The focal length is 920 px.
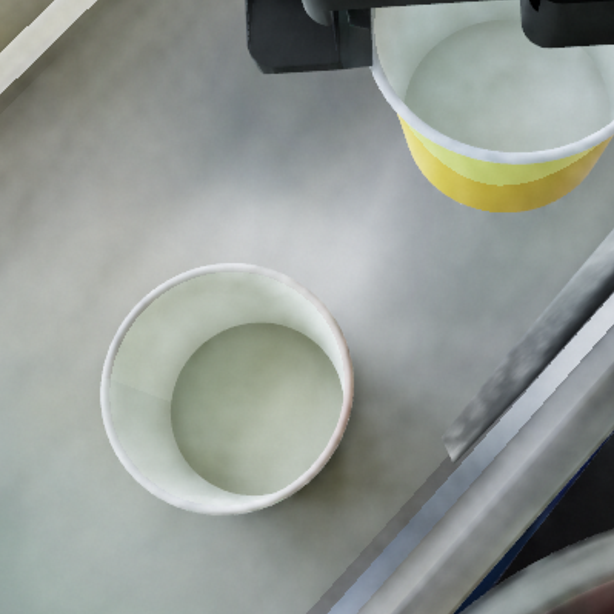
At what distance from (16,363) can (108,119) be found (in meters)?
0.114

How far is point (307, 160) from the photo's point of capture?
40.3 cm

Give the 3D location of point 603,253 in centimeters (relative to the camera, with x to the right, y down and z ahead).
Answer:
(12.2, -2.2, 37.1)

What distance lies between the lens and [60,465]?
385mm

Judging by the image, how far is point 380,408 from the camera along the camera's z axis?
14.58 inches

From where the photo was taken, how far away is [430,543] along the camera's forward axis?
327 millimetres

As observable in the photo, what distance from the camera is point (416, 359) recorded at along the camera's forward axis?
1.224ft

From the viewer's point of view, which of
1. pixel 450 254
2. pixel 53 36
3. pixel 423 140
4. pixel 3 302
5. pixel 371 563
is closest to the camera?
pixel 423 140

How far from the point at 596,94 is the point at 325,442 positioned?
165mm

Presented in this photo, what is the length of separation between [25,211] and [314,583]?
0.203 metres

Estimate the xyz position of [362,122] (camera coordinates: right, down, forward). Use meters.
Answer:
(0.025, -0.080, 0.404)

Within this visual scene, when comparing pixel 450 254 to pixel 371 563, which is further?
pixel 450 254

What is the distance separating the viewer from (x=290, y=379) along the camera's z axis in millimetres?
372

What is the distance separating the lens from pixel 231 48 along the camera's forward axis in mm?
422

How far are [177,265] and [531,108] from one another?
165 mm

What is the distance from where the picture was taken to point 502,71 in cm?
31.8

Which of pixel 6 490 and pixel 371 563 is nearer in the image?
pixel 371 563
